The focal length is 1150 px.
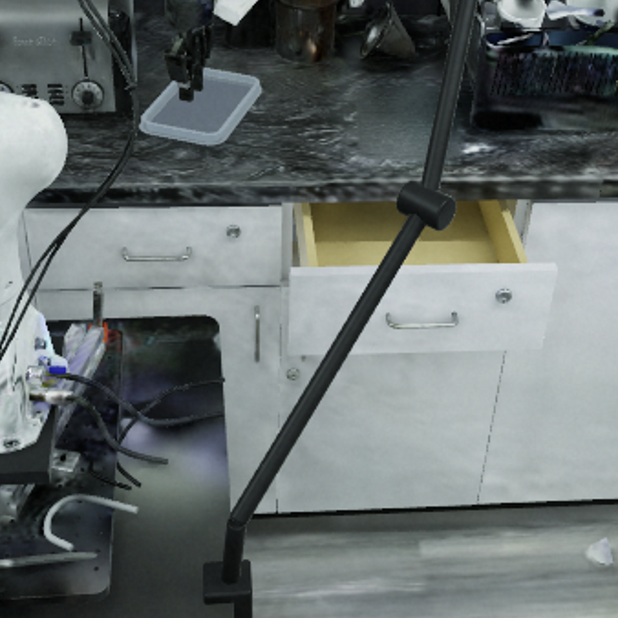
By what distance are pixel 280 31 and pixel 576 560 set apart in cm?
119.3

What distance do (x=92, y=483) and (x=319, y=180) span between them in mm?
620

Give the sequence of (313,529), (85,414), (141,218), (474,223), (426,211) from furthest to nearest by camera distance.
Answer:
(313,529), (474,223), (141,218), (85,414), (426,211)

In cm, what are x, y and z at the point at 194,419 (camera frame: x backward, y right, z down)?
(-150.2, -14.9, 14.4)

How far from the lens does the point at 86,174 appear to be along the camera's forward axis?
1762 millimetres

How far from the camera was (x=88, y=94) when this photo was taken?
1.839m

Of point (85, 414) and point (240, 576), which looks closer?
point (240, 576)

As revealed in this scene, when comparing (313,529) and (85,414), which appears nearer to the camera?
(85,414)

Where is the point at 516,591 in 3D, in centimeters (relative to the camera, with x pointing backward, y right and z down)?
(-224.9, 40.8, 55.6)

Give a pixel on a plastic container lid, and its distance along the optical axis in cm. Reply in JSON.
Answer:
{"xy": [169, 119], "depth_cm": 189.7}

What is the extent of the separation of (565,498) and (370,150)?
88.1 centimetres

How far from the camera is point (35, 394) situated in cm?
139.9

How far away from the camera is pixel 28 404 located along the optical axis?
140.1 cm

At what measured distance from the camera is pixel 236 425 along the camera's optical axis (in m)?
2.095

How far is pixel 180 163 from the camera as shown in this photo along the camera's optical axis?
1.796 metres

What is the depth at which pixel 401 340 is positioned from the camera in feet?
5.782

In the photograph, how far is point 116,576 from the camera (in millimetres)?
1314

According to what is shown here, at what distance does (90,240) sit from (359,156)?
445 millimetres
